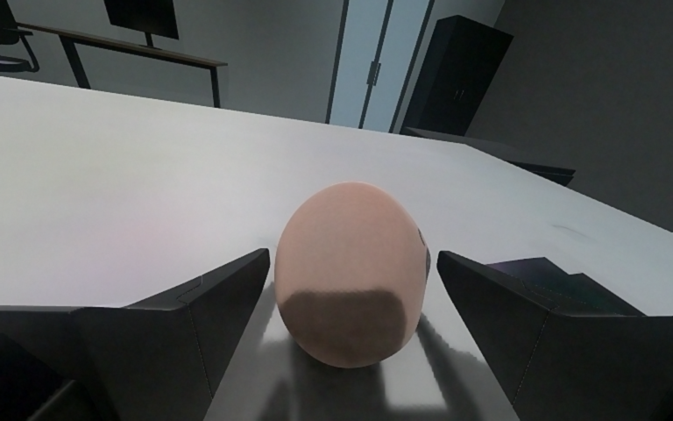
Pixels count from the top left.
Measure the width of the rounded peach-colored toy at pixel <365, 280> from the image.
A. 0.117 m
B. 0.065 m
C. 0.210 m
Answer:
B
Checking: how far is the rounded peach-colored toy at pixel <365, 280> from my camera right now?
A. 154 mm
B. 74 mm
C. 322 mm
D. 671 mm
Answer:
B
